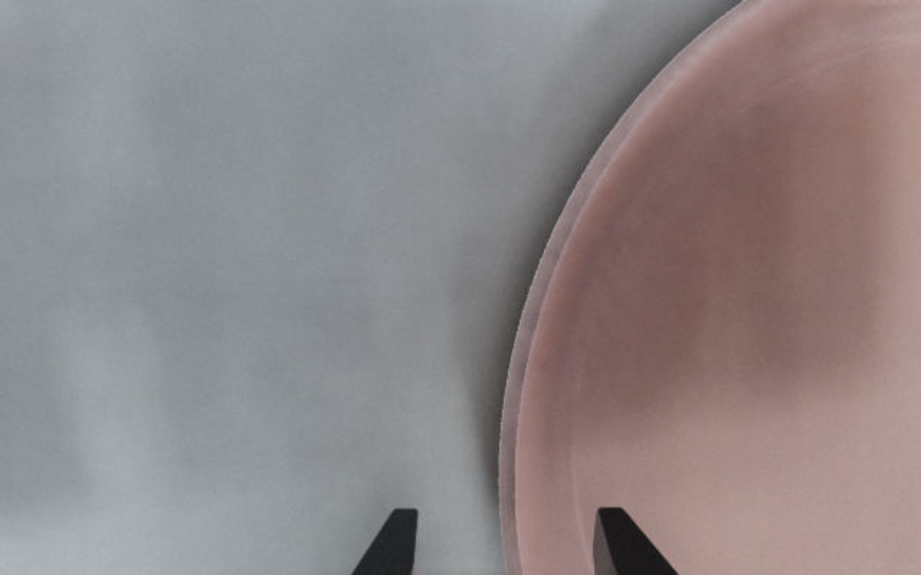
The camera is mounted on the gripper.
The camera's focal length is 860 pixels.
Operator: Seen from my wrist camera, is the point at (832, 171) above or below my line, and how far?
A. 3.8 centimeters up B. 3.8 centimeters down
Robot: A
Operator: Under 2.6 centimeters from my fingertips to the point at (441, 394)?
A. No B. Yes
Robot: A
Operator: Does the TCP fall short of the point at (920, 362) after 2 centimeters along its heading?
A. No B. Yes
Robot: B
Operator: remaining fingertip advance to the point at (832, 171)?
A. 6.4 centimeters B. 13.3 centimeters
Robot: A
Operator: Where's the point at (832, 171) relative to the claw, left or right?
A. left B. right
Robot: B
Operator: Sideways, where's the point at (920, 362) compared to the fingertips?
A. 9.2 centimeters right B. 9.2 centimeters left
Robot: A
